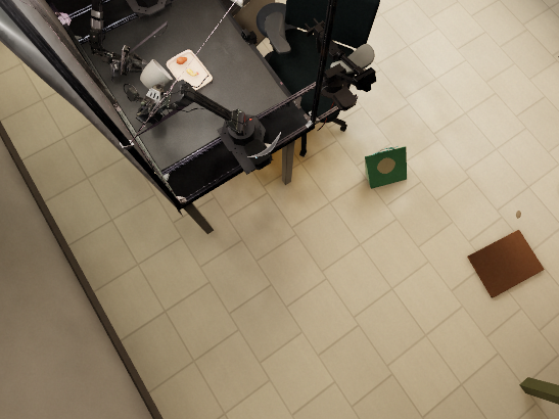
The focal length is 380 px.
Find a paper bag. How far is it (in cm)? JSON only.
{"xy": [376, 168], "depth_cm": 246.5}
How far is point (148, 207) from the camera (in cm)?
252.7
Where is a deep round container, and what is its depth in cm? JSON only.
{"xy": [158, 73], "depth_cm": 181.6}
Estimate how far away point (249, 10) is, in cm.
252.1
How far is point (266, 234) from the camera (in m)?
2.526
